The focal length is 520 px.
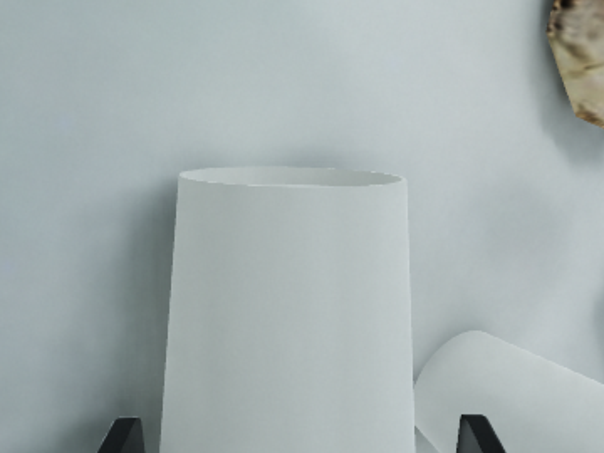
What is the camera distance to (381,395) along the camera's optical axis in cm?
11.3

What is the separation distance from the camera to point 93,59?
12.5 cm

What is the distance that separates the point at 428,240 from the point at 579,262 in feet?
0.356

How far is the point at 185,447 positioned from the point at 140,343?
4.4cm

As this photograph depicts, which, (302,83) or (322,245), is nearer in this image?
(322,245)

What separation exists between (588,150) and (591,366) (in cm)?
14.1

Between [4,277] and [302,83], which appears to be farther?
[302,83]

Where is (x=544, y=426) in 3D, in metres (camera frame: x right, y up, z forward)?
(0.082, -0.069, 0.173)

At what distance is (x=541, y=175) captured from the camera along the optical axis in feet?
0.730

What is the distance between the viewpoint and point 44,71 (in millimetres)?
120

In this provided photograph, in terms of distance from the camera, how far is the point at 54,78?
0.399 feet

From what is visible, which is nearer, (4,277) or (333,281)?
(333,281)

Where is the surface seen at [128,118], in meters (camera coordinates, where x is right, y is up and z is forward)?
(-0.043, 0.026, 0.132)

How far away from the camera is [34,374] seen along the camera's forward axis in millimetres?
138

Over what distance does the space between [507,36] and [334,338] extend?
13.8cm

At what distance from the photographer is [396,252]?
0.115 m

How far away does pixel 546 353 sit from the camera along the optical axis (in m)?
0.270
